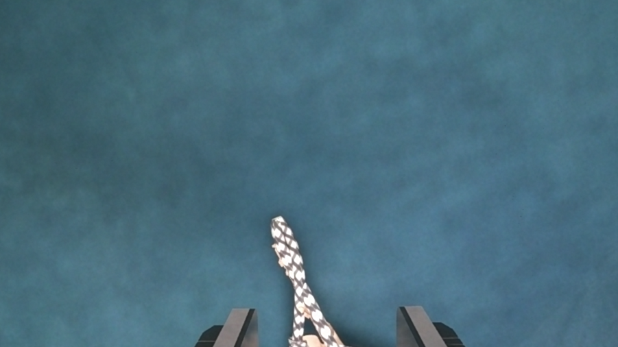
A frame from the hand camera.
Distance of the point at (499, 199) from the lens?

Approx. 8.1 in

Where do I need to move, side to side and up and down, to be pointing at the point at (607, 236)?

Right by 4.6 in, up by 0.7 in

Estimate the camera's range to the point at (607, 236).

Approx. 8.3 in

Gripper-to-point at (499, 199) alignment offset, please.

Right by 2.8 in, up by 1.3 in

